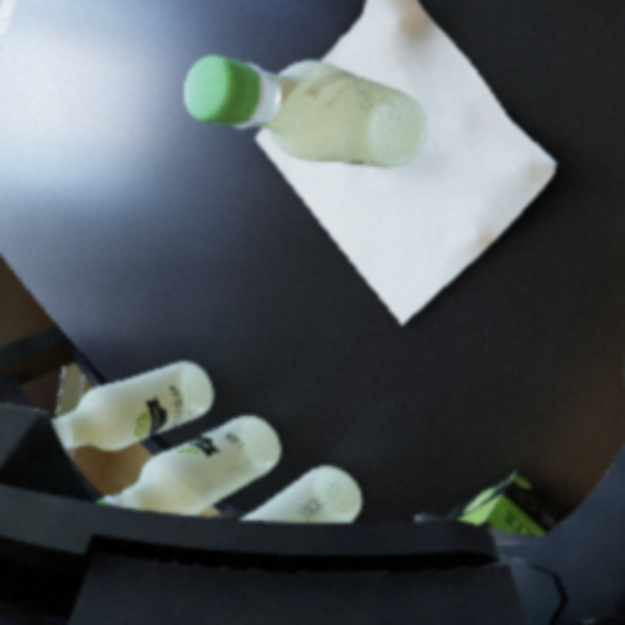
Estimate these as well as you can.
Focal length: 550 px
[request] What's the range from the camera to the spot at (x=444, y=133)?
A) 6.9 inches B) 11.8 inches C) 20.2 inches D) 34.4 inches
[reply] B)
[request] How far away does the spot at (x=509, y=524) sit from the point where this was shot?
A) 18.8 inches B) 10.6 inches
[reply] B)
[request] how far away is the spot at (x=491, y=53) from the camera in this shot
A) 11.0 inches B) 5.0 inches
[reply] A)
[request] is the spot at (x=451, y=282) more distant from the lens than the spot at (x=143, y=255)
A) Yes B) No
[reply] B)
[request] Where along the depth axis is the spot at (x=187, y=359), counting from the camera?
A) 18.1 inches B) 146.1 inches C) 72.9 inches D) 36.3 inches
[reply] A)
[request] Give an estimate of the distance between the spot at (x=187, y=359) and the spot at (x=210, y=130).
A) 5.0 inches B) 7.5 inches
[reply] B)
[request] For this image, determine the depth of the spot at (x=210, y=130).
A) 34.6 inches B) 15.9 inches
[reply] B)
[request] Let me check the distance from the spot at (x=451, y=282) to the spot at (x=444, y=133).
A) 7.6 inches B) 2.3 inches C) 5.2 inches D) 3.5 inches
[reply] D)
